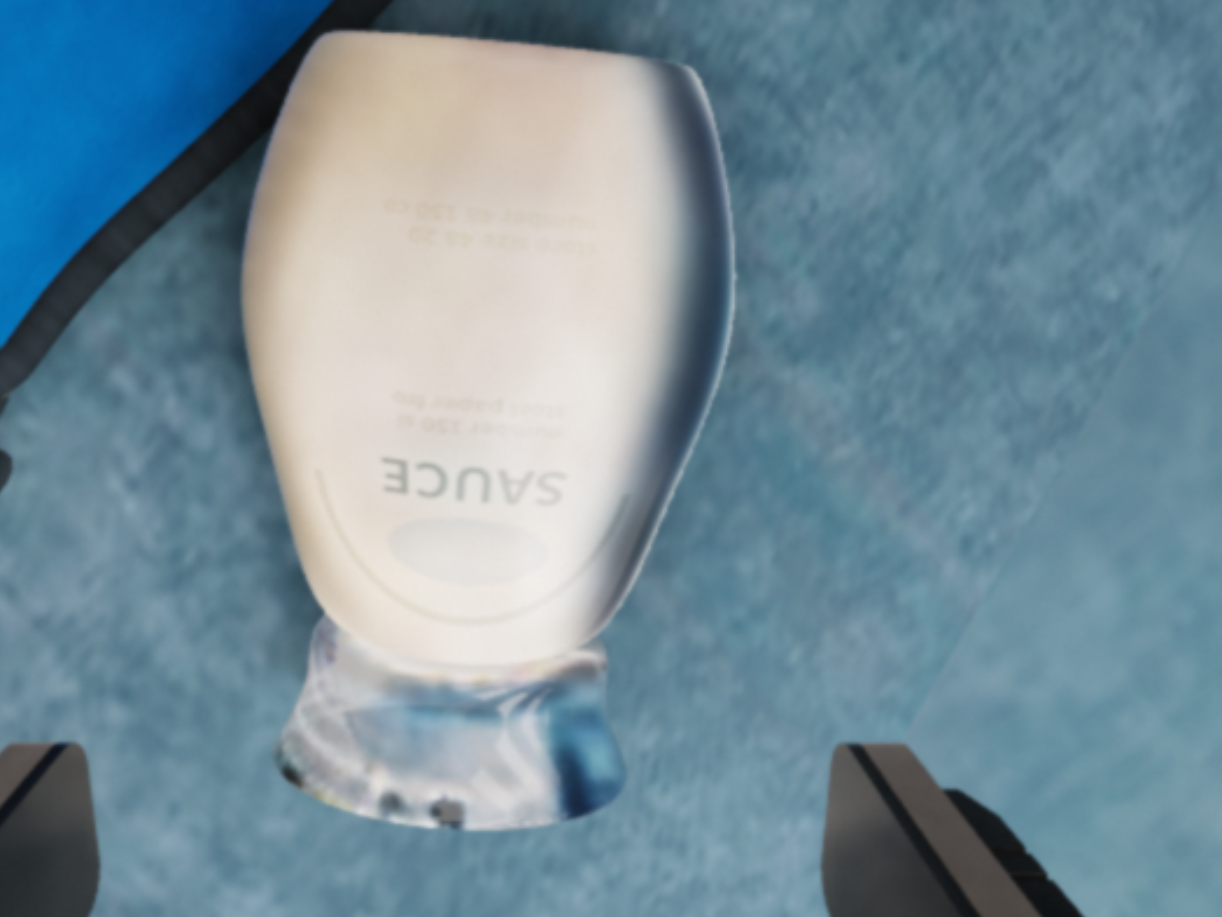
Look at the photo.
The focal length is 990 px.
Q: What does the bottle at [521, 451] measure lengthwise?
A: Approximately 5.8 inches
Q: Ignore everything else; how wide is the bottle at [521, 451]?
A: Approximately 3.2 inches
